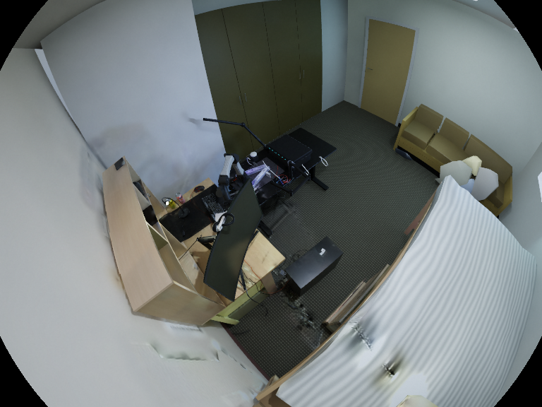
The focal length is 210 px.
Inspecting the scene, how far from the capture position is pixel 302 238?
2.469 m

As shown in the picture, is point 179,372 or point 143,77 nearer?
point 179,372

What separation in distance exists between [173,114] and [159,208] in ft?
3.143

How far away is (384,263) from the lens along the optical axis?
6.985 ft

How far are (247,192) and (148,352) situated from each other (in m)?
1.080

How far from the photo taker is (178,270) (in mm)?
1061

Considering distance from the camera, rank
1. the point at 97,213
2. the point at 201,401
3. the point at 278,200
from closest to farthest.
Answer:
the point at 201,401, the point at 97,213, the point at 278,200

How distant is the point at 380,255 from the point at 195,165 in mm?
2459

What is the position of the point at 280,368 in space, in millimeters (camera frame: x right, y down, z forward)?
(96, 1658, 1633)

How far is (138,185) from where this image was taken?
1386 mm

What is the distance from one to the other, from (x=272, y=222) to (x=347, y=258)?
1.033m

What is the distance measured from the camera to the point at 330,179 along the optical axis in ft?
9.677

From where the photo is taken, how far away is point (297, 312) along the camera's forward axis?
197.0 cm

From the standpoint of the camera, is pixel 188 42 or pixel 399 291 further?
pixel 188 42

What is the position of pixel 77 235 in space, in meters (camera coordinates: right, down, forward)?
(-0.874, 0.145, 0.641)

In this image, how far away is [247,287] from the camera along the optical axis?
144.3 centimetres

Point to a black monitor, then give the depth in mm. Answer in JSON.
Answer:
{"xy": [226, 273], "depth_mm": 1196}

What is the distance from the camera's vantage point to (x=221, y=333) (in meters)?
1.610
